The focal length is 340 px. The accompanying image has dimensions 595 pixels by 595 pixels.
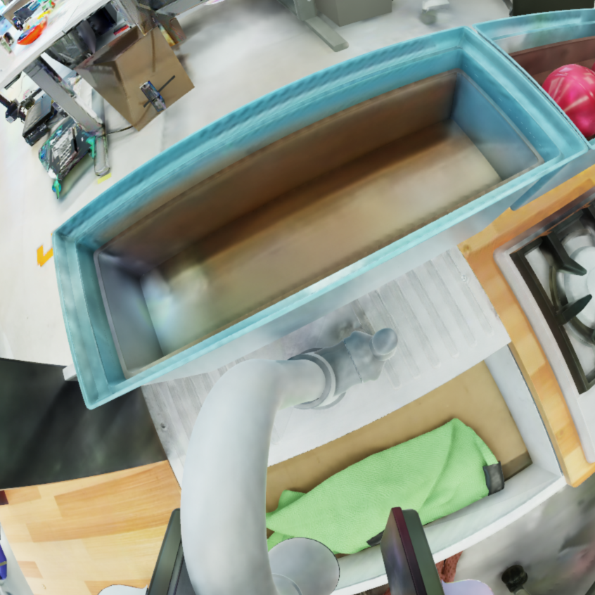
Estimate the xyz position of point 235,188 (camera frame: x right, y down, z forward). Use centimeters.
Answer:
(-3.4, -5.9, 17.7)

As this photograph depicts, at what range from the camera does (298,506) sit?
1.005ft

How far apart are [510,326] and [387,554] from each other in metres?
0.238

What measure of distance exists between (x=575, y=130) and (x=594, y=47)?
0.175 metres

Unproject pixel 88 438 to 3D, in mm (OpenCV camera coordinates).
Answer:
(-152, 104, 202)

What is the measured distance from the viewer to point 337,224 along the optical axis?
18.7cm

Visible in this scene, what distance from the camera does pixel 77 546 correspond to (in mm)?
274

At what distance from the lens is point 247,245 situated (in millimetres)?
194

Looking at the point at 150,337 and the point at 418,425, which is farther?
the point at 418,425

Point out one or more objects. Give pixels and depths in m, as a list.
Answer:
- faucet (241, 406): 0.079 m
- tap lever (367, 361): 0.209 m
- blue planter bin (399, 154): 0.189 m

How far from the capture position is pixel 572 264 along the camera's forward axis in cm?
21.7

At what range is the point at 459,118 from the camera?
0.593 ft

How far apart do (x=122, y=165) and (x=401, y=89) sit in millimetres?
1299

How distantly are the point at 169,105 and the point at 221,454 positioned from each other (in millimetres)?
1460

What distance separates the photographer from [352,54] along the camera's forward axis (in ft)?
3.461

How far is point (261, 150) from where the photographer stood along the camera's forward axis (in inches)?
6.40

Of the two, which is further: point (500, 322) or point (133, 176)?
point (500, 322)

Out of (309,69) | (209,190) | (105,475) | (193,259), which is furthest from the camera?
(309,69)
